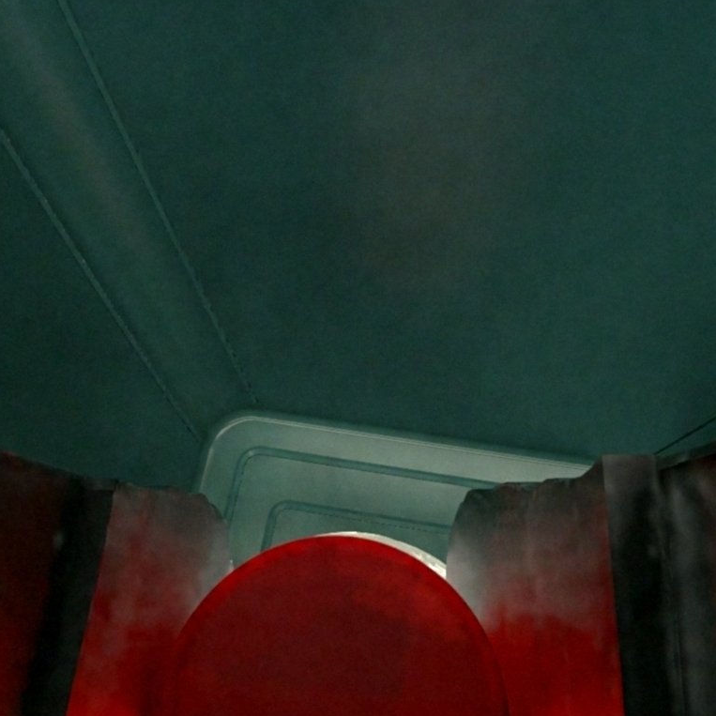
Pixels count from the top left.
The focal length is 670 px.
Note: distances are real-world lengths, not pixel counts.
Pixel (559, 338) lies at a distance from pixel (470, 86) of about 99 mm.
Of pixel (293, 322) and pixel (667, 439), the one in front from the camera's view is pixel (293, 322).
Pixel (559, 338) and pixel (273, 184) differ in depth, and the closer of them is pixel (273, 184).
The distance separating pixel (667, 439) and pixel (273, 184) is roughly 191 mm.
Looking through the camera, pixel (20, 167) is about 144 mm away.
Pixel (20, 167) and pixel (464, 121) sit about 94 mm from each other.
